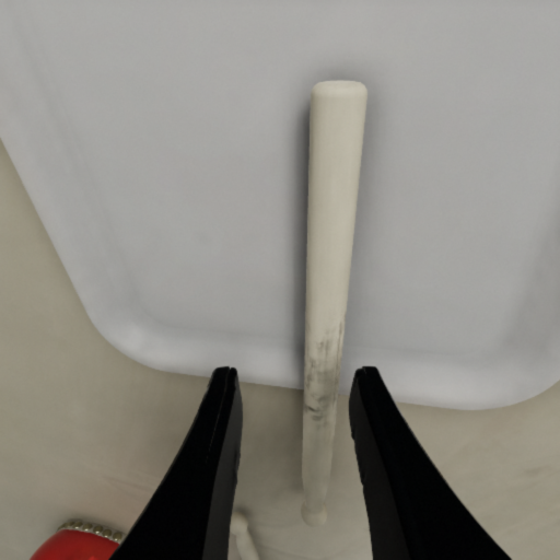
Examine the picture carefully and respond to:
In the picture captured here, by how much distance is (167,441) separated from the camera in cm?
25.0

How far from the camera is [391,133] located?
0.107 m

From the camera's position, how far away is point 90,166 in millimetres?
136

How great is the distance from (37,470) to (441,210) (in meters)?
0.401

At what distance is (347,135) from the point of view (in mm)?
94

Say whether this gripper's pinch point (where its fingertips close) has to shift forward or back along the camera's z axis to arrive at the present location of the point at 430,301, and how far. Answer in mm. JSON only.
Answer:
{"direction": "forward", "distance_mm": 21}

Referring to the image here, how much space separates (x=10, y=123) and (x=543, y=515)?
30.6 cm

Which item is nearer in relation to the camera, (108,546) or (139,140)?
(139,140)

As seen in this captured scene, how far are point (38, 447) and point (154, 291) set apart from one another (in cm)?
24.1

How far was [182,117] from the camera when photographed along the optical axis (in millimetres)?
118

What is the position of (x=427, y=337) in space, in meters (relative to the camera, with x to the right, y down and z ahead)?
(0.058, 0.023, 0.147)

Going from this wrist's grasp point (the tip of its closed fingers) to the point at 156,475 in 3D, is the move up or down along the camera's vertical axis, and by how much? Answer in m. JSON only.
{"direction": "down", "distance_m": 0.116}

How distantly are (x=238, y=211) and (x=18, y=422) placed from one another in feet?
0.912

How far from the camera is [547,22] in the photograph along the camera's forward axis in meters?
0.086

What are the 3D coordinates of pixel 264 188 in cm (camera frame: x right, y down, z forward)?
(-0.5, -3.1, 12.6)

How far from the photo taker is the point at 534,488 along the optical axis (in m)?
0.191

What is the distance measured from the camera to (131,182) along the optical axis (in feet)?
0.447

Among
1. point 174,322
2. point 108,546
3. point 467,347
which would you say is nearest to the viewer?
point 467,347

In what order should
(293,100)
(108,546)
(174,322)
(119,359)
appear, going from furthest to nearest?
(108,546) → (119,359) → (174,322) → (293,100)

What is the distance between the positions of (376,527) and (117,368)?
6.63 inches

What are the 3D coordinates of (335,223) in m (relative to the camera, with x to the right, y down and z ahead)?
(0.016, -0.016, 0.107)

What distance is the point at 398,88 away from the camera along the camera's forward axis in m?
0.100

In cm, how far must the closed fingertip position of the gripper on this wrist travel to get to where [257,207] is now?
6.3

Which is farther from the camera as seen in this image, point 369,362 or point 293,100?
point 369,362

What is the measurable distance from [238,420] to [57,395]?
0.196 m

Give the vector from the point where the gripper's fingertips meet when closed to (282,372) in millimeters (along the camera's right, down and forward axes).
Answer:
(-3, 8, 53)
